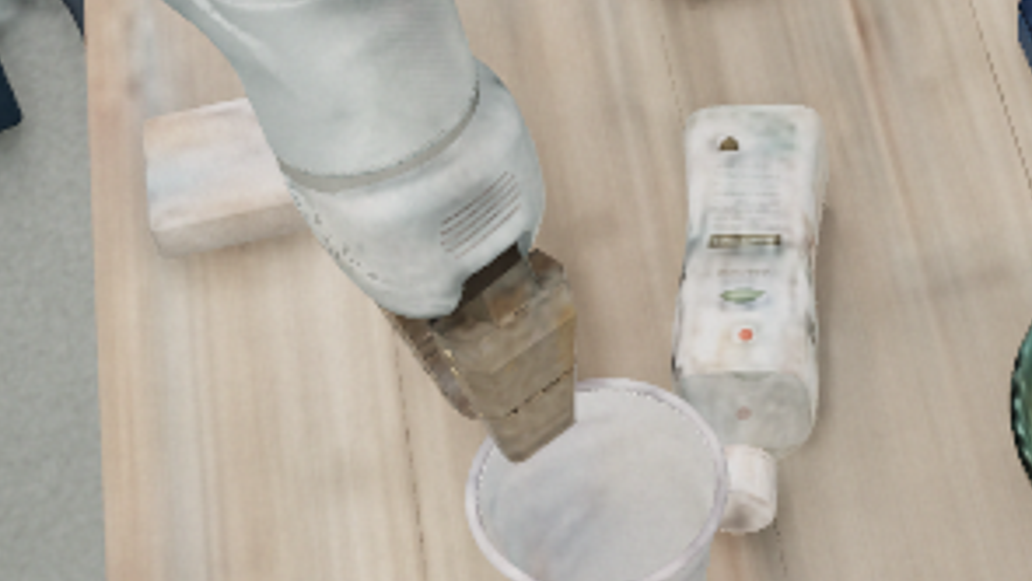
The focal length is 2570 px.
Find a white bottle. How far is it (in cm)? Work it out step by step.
Pixel: (750, 246)
Edge pixels: (679, 276), (814, 282)
Size in pixels = √((814 − 679)² + (282 − 276)²) = 135 px
Physical size ≈ 6.0 cm
Depth = focal length × physical size ÷ size in pixels = 2570 × 6.0 ÷ 135 = 114.2 cm
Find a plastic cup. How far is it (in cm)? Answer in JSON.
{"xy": [652, 467], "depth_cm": 105.7}
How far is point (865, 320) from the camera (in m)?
1.19
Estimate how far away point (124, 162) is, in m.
1.30
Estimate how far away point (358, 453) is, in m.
1.19
